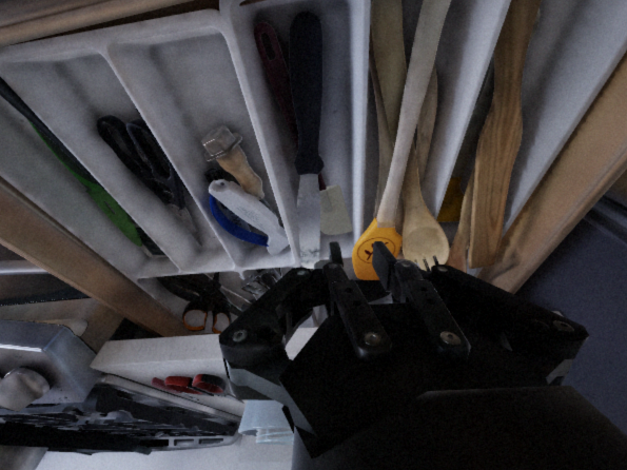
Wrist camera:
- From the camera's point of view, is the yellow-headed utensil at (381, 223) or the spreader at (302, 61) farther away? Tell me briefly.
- The yellow-headed utensil is the more distant one.
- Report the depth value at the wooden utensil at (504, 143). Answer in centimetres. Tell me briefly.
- Looks like 20.9 cm.
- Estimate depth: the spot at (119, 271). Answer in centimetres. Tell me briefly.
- Somewhere near 35.5 cm.
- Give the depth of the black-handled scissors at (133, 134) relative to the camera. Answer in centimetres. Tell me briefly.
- I'd say 21.7 cm.
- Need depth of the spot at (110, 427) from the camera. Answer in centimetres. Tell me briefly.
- That's 53.4 cm.
